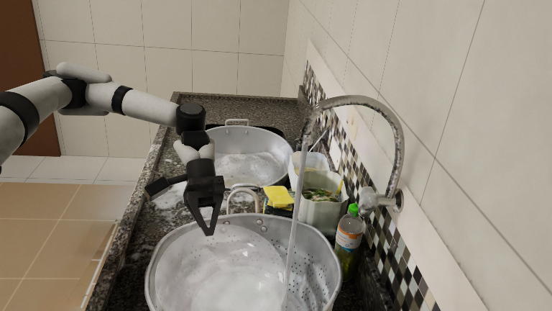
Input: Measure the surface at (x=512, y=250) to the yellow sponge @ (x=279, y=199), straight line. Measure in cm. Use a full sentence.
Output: The distance of the surface at (x=512, y=250) from the yellow sponge @ (x=279, y=199) is about 75.9 centimetres.
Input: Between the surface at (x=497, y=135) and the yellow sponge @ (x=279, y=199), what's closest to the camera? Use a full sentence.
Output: In the comparison between the surface at (x=497, y=135) and the yellow sponge @ (x=279, y=199), the closer to the camera is the surface at (x=497, y=135).
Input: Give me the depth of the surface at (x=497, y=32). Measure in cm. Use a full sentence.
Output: Measured from the camera, the surface at (x=497, y=32) is 56.1 centimetres away.
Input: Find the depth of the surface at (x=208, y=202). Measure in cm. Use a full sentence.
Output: The camera sees the surface at (x=208, y=202) at a depth of 77.2 centimetres.
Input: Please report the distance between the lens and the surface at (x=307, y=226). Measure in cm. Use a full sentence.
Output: From the viewpoint of this photo, the surface at (x=307, y=226) is 110.1 centimetres away.
